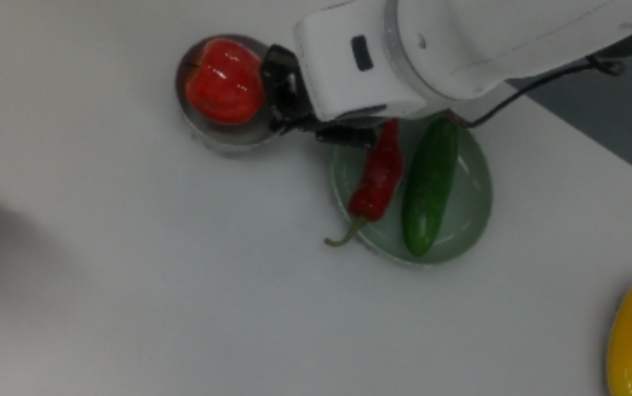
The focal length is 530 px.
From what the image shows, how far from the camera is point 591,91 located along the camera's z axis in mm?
1930

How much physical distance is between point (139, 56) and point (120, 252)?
8.13 inches

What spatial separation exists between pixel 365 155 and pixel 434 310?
183mm

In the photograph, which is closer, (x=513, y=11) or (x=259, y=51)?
(x=513, y=11)

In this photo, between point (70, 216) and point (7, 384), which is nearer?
point (7, 384)

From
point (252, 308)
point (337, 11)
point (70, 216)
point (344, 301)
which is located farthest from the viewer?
point (344, 301)

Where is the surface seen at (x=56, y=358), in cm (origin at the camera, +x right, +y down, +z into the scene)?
(-22.5, 13.9, 43.7)

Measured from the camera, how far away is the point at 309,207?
56.7 centimetres

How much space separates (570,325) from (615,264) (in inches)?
4.42

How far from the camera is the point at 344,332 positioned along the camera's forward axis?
54.5 cm

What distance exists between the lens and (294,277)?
0.54 metres

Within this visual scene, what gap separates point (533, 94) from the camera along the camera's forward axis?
1.83 metres

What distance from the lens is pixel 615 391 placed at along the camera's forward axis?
0.63 m

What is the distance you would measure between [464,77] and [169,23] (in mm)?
364

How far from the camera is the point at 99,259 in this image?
0.47 m

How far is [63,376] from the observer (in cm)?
43.6

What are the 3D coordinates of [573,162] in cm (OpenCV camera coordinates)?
(32.7, -4.5, 72.7)
